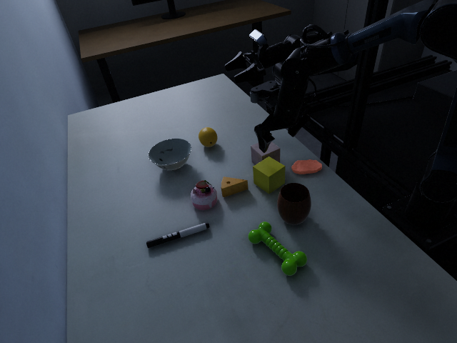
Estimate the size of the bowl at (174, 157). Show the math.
Physical span ≈ 12.0 cm
Edges: (148, 154), (189, 154)
Span in the image = 189 − 148 = 41 px
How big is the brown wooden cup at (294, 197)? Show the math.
Physical span ≈ 9.5 cm
Edges: (294, 182), (294, 225)
Span in the image = 225 − 182 = 43 px
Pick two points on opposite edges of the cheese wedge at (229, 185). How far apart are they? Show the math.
Physical span ≈ 7.2 cm
Edges: (220, 187), (247, 184)
Span in the image = √((247 − 220)² + (187 − 184)²) = 27 px
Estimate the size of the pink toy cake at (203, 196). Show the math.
Physical span ≈ 7.4 cm
Edges: (203, 180), (203, 209)
Span in the image = 209 − 180 = 29 px
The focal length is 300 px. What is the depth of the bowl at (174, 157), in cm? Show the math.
Depth = focal length × physical span / span in the image = 300 × 12.0 / 41 = 87.8 cm
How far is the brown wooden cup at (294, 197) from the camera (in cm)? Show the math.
Depth = focal length × physical span / span in the image = 300 × 9.5 / 43 = 66.3 cm
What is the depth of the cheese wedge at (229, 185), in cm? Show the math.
Depth = focal length × physical span / span in the image = 300 × 7.2 / 27 = 80.0 cm
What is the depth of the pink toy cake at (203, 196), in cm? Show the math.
Depth = focal length × physical span / span in the image = 300 × 7.4 / 29 = 76.6 cm
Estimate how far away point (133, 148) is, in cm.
100.8
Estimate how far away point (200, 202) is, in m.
0.746
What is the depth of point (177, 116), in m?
1.147
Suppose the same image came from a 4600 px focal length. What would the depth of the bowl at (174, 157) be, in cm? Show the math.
Depth = focal length × physical span / span in the image = 4600 × 12.0 / 41 = 1346.3 cm
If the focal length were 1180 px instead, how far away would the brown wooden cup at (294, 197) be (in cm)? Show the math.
Depth = focal length × physical span / span in the image = 1180 × 9.5 / 43 = 260.7 cm
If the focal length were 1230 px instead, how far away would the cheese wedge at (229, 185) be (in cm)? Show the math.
Depth = focal length × physical span / span in the image = 1230 × 7.2 / 27 = 328.0 cm
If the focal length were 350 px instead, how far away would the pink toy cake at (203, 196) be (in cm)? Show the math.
Depth = focal length × physical span / span in the image = 350 × 7.4 / 29 = 89.3 cm
